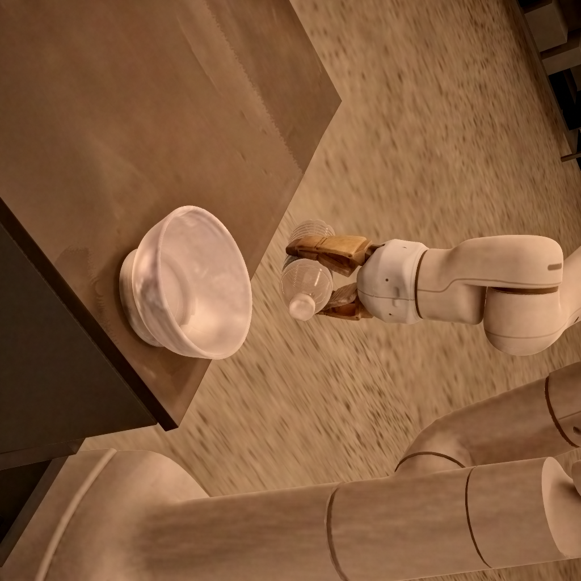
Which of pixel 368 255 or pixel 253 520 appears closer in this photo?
pixel 368 255

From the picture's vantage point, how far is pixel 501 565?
1205mm

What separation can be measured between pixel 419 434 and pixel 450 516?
212 millimetres

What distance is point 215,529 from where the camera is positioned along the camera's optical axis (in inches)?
55.33

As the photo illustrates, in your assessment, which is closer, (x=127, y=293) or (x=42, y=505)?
(x=127, y=293)

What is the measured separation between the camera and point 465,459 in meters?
1.341

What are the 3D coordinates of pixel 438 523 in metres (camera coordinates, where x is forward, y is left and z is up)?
(1.214, -0.199, -0.315)

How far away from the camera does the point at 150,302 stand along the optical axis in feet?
2.313

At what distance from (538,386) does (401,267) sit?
0.443 m

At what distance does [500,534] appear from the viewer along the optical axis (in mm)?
1173

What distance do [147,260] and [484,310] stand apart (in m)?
0.414

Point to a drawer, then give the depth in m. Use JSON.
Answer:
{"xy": [63, 448], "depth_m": 0.835}

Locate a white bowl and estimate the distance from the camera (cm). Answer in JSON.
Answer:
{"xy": [194, 272], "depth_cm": 80.6}

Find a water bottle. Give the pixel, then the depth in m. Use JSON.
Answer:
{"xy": [318, 280], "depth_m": 1.015}

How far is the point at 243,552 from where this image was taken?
53.68 inches

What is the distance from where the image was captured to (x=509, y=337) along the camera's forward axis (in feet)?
3.057

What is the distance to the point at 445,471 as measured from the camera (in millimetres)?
1288

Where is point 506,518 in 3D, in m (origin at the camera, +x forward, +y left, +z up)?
(1.167, -0.280, -0.296)

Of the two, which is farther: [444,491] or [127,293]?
[444,491]

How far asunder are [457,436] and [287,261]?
1.534ft
